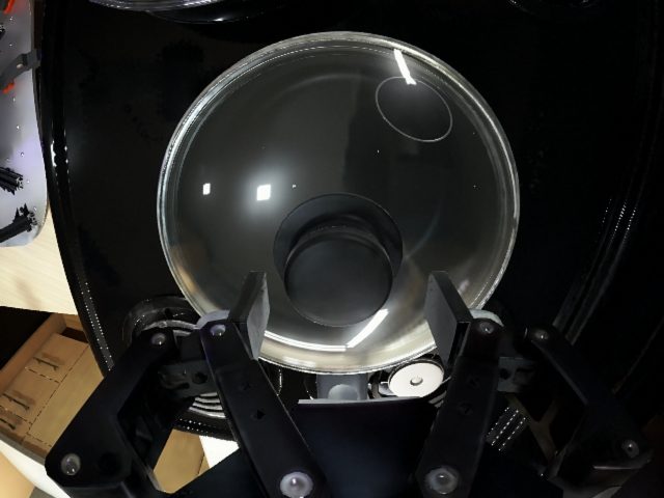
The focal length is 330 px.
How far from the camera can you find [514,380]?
93 millimetres

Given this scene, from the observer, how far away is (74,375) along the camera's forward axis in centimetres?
121.5

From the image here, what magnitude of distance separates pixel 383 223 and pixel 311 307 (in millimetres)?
45

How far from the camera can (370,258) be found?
118 mm

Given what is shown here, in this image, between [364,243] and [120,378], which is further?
[364,243]

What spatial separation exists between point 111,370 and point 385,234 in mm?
112

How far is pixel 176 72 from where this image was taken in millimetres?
204

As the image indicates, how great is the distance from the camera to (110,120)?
0.219m

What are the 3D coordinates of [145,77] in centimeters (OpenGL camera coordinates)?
(-14.2, 13.1, -20.5)

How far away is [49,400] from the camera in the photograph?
40.78 inches

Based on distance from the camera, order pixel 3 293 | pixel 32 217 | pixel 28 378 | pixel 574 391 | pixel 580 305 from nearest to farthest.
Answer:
pixel 574 391 → pixel 580 305 → pixel 32 217 → pixel 3 293 → pixel 28 378

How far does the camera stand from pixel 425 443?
0.055m

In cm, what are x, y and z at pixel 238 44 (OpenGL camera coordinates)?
(-6.6, 14.3, -19.7)

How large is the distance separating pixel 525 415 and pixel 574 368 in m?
0.026

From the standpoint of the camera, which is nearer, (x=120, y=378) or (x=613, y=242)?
(x=120, y=378)

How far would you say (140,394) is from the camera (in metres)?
0.072

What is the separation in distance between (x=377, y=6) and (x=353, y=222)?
0.539 feet
